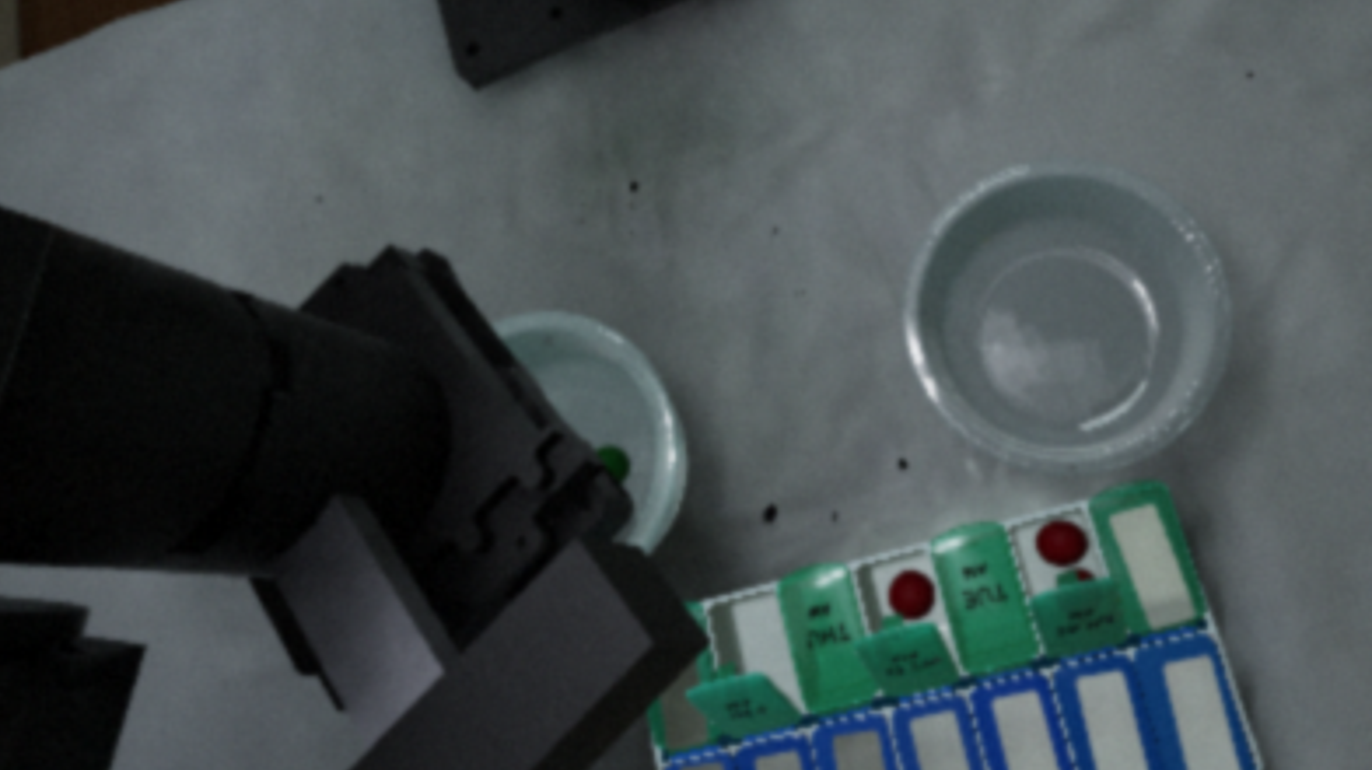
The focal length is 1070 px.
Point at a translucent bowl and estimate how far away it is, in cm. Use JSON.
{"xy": [1093, 313], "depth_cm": 38.4}
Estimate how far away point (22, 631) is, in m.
0.167
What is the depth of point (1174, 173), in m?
0.397
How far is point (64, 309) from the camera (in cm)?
16.7
